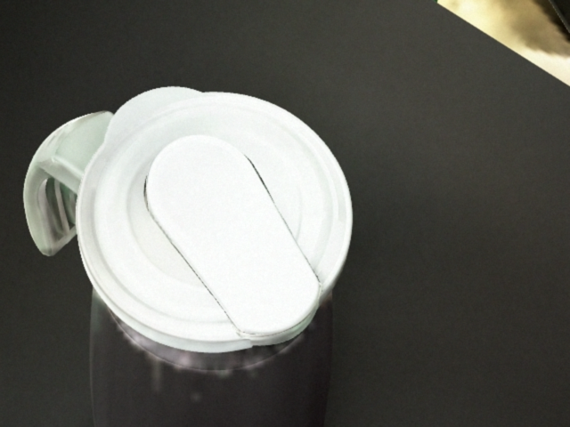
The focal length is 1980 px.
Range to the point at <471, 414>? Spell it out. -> eight hundred forty-seven millimetres
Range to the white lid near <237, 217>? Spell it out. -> six hundred eighteen millimetres
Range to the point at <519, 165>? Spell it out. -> eight hundred ninety-eight millimetres
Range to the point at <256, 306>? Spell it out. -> six hundred six millimetres
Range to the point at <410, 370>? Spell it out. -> eight hundred fifty-five millimetres
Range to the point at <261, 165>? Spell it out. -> six hundred twenty-seven millimetres
